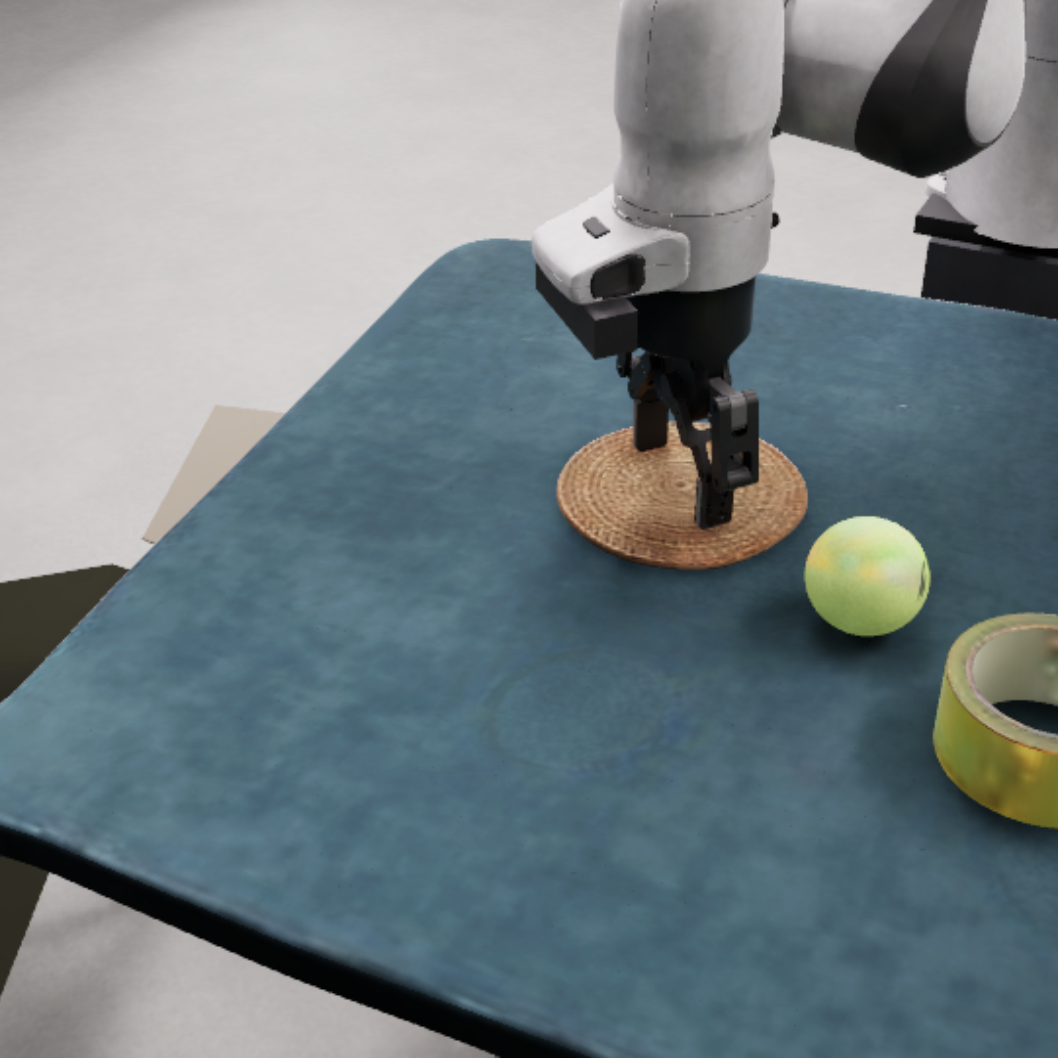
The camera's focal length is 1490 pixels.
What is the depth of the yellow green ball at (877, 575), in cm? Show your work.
True span ≈ 6.4 cm
Endpoints: (805, 575), (930, 575)
Span in pixels = 930 − 805 = 125 px
Depth = focal length × true span / span in pixels = 1490 × 6.4 / 125 = 76.3 cm
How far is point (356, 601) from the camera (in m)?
0.890
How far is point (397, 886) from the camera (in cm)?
71.5
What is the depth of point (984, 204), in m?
1.172
